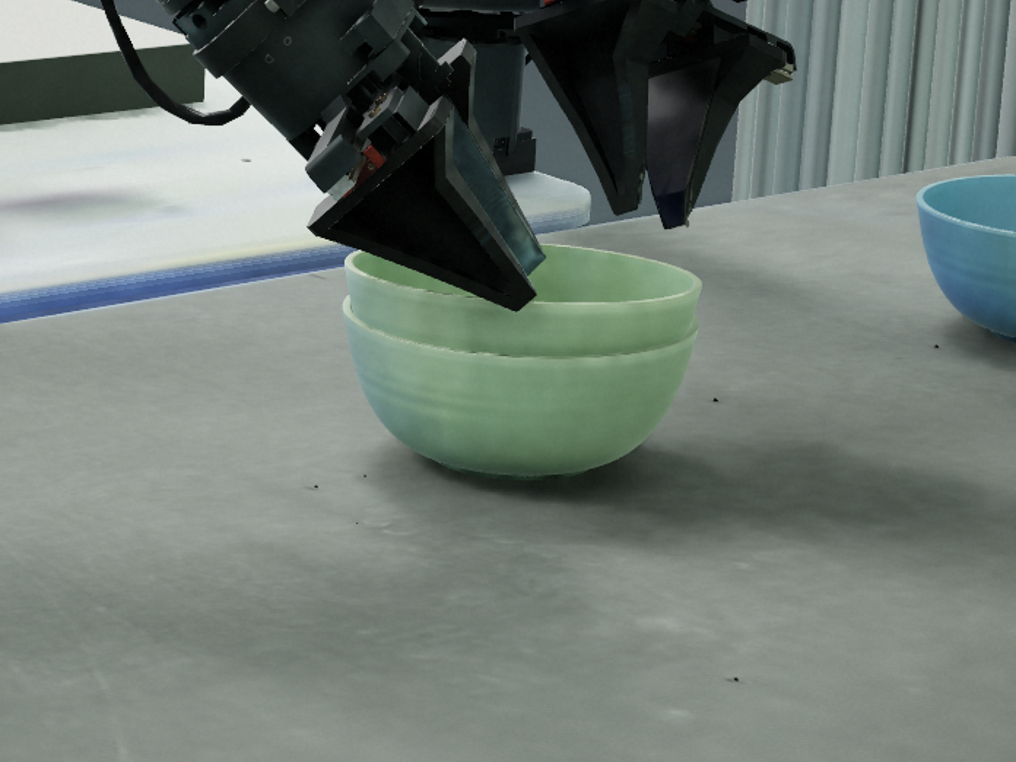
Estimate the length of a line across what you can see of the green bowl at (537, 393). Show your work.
Physical size ≈ 11.5 cm
Opposite edges: (359, 383), (672, 401)
Apparent size = √((672 - 359)² + (401 - 383)²) = 314 px
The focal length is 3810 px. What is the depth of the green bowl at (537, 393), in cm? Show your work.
Distance = focal length · physical size / apparent size = 3810 · 11.5 / 314 = 139.5 cm
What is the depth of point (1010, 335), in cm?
163.3
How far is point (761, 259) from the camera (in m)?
1.778
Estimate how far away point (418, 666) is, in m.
1.202
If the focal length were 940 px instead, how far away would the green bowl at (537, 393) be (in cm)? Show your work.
Distance = focal length · physical size / apparent size = 940 · 11.5 / 314 = 34.4 cm
